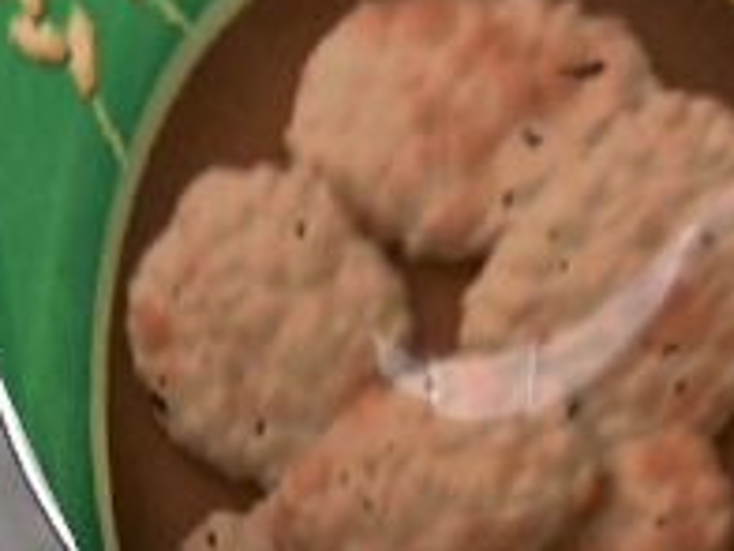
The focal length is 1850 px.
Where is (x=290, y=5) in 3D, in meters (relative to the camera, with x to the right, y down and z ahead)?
(-0.005, -0.017, 0.115)

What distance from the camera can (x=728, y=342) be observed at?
4.63 inches

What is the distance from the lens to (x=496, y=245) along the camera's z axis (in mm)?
113

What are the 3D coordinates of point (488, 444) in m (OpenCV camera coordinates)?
(0.008, 0.011, 0.115)

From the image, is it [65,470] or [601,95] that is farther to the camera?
[65,470]

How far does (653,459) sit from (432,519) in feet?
0.048

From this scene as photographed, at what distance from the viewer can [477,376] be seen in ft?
0.375

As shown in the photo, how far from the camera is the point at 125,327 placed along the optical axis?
0.125 m

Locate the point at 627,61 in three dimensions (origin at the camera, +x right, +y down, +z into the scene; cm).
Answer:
(1.6, -1.3, 11.4)

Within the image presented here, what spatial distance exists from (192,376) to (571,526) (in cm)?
2.7

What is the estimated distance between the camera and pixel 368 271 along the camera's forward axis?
115mm

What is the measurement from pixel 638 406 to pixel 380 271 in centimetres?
1.8

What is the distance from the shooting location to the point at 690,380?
0.117 metres

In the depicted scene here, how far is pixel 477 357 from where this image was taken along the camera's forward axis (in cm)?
11.4

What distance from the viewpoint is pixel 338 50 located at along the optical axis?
4.49 inches

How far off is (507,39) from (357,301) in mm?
19

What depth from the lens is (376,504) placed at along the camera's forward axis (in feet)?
0.387

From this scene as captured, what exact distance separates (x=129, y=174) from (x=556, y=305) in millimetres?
29
